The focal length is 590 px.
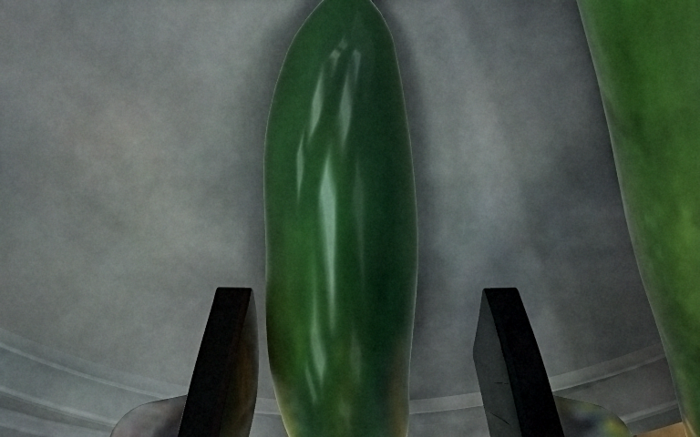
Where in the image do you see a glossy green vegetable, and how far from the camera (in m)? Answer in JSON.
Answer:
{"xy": [369, 270], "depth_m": 0.105}

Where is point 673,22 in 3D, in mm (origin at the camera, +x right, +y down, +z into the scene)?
(38, -23, 70)

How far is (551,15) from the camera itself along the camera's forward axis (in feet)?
0.339

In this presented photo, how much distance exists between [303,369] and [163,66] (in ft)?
0.203

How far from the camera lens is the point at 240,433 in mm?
107

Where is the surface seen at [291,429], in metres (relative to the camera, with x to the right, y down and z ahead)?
(-0.013, 0.045, 0.127)

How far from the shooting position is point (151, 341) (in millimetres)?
153

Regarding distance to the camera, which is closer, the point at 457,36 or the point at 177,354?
the point at 457,36

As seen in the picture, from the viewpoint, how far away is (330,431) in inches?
4.69

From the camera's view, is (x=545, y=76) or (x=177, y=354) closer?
(x=545, y=76)

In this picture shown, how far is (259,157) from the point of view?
12.0 centimetres

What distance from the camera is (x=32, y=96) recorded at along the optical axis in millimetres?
112

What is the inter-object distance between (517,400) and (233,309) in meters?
0.054

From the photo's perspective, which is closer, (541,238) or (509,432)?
(509,432)

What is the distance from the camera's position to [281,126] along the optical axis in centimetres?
9.5

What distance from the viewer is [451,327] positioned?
0.150 meters

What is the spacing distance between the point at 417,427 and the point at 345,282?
8.6cm
